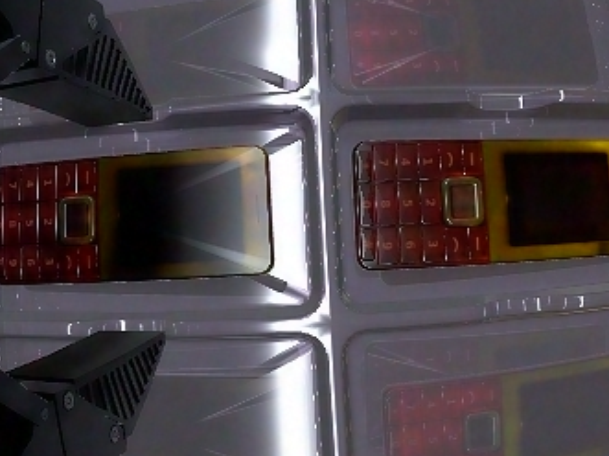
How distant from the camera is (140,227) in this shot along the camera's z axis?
0.231 m

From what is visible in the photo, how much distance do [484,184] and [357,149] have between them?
0.057m

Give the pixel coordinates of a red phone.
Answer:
(229, 205)

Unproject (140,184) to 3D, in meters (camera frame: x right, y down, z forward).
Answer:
(-0.071, -0.018, 0.232)

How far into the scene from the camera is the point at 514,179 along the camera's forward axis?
0.231 m

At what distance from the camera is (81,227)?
0.231 metres

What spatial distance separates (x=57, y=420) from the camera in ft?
0.400

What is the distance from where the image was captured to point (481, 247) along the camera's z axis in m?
0.228

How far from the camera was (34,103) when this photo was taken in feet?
0.505

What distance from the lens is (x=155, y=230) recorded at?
0.757 feet

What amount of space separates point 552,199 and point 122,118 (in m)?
0.182

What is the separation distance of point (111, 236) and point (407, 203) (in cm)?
12.8

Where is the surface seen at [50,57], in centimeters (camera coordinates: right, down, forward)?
(-6.5, -4.2, 12.6)

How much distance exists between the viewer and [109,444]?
0.477ft
